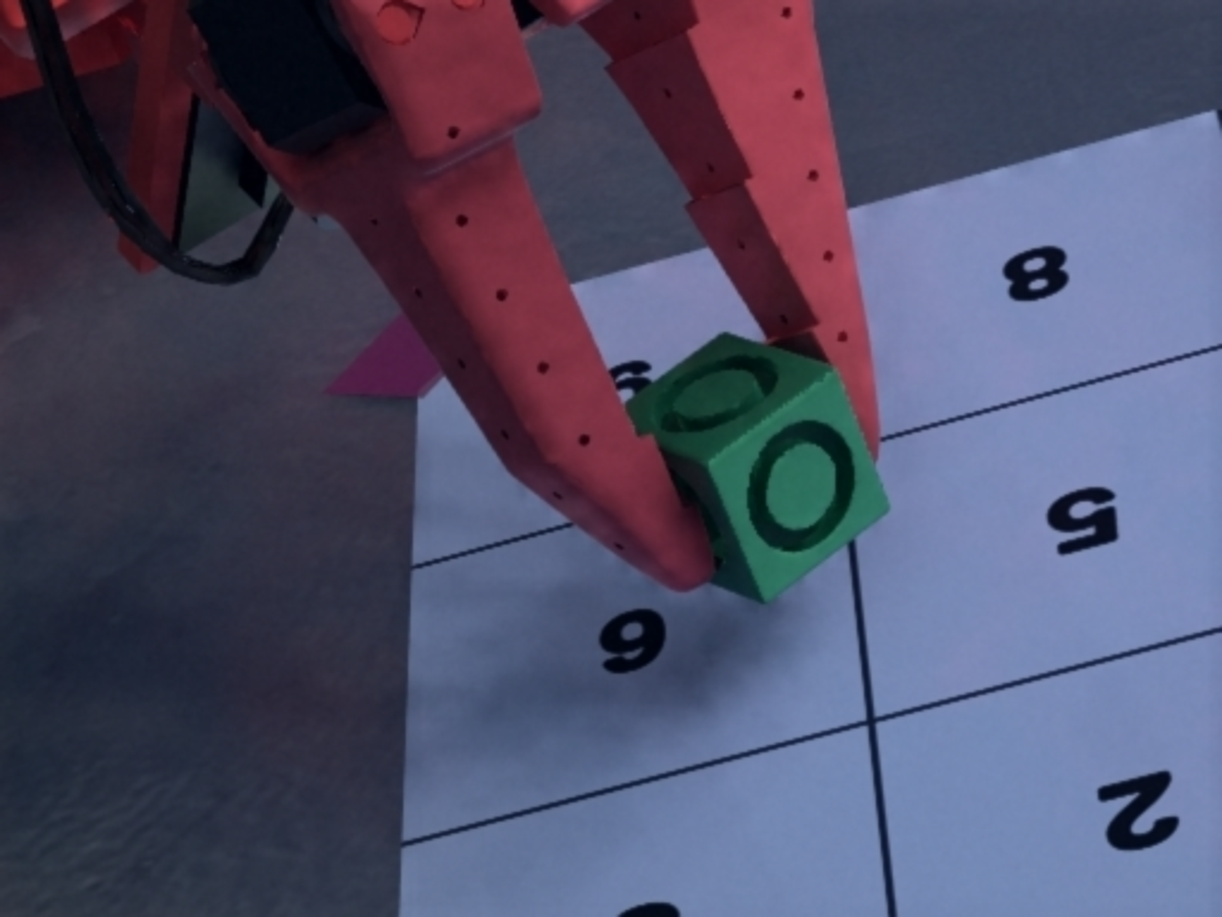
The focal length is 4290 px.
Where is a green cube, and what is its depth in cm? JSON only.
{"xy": [774, 414], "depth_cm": 51.3}
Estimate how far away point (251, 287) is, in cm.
65.3
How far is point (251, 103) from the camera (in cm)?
51.6
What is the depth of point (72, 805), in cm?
55.8
